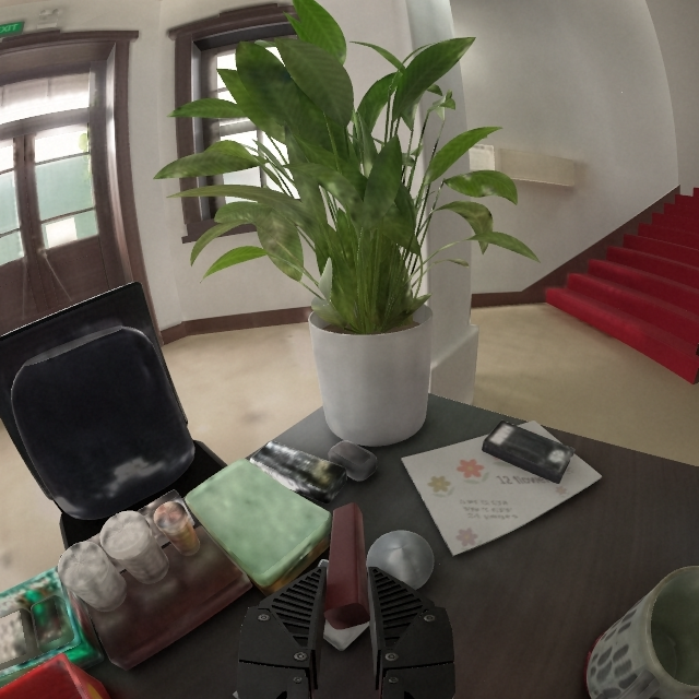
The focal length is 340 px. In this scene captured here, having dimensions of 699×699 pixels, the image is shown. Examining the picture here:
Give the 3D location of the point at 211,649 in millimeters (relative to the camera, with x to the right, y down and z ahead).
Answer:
(-114, 247, 188)

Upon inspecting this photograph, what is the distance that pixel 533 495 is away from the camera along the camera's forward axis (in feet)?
1.027

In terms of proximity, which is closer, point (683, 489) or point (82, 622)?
point (82, 622)

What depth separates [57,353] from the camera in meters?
0.509

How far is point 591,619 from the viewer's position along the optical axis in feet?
0.563

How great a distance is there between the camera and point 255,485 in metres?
0.323

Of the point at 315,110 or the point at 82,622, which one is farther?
the point at 315,110

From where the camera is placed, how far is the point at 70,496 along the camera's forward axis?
1.601 feet

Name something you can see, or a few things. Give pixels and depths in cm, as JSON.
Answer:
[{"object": "potted plant", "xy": [358, 329], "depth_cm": 42.9}, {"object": "dark maroon bar", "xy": [346, 579], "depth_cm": 14.6}, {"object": "pale green block", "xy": [239, 502], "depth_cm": 30.0}, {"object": "small black case", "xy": [552, 465], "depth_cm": 32.8}, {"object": "reddish-brown box", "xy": [181, 611], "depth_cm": 19.8}, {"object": "white printed card", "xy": [466, 496], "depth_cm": 33.1}]

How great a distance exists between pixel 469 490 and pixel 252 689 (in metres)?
0.323

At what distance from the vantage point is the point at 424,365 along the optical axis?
0.405 meters

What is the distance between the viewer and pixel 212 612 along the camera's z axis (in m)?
0.216

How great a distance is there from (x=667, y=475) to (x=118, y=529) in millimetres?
610

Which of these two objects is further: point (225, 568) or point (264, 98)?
point (264, 98)

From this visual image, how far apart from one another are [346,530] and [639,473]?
0.389 metres

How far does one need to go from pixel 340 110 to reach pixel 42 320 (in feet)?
2.347

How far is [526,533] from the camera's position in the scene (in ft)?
0.908

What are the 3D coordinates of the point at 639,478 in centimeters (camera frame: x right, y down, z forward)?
(36.3, 16.2, 29.7)
